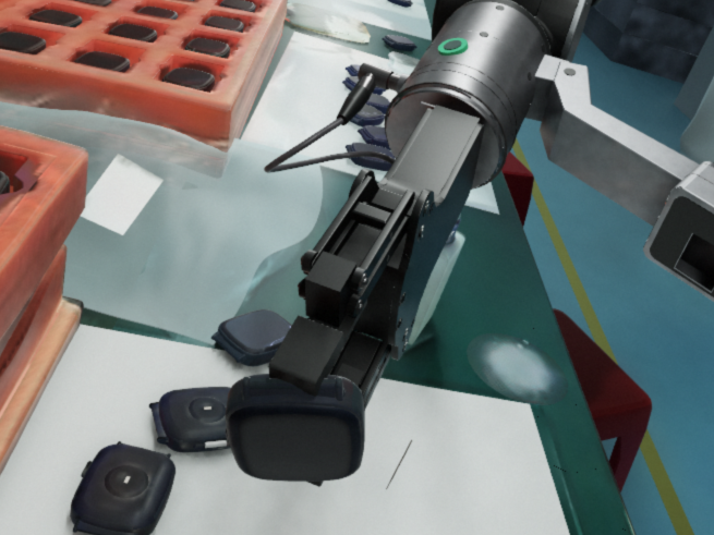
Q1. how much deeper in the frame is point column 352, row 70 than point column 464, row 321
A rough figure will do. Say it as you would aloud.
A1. forty-five centimetres

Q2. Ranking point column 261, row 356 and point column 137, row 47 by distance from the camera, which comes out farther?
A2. point column 137, row 47

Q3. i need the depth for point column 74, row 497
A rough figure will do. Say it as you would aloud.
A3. thirty-six centimetres

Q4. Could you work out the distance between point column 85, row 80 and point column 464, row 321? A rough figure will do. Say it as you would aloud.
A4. thirty-eight centimetres

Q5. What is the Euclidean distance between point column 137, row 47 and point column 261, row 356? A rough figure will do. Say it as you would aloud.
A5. forty centimetres

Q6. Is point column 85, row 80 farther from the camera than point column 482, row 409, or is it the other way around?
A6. point column 85, row 80

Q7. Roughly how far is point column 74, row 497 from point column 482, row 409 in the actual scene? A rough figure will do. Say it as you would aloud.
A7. twenty-seven centimetres

